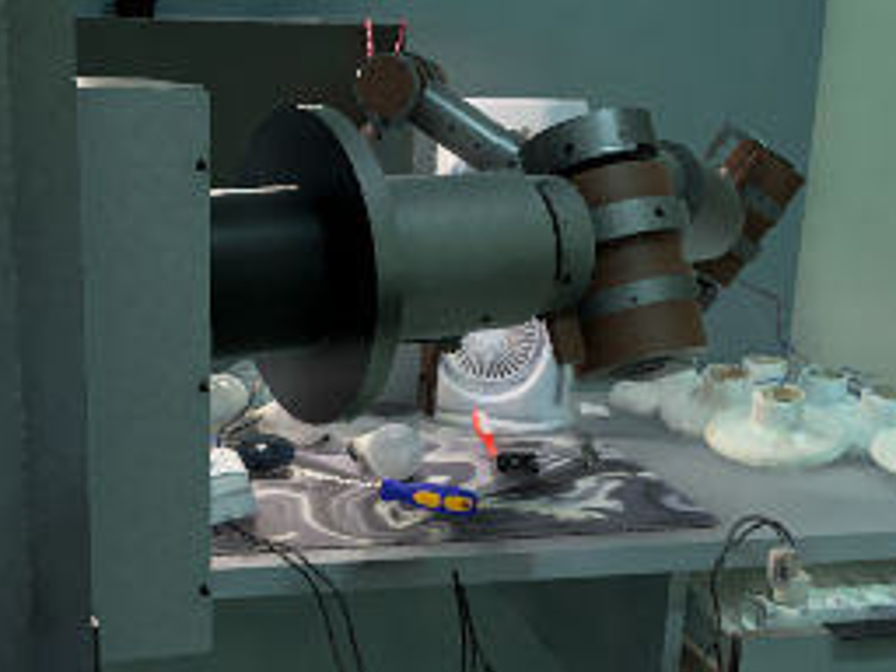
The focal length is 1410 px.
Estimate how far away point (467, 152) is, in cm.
124.6
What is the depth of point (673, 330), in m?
0.834
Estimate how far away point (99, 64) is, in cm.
138.3
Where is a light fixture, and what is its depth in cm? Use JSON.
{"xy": [747, 439], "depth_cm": 141.8}
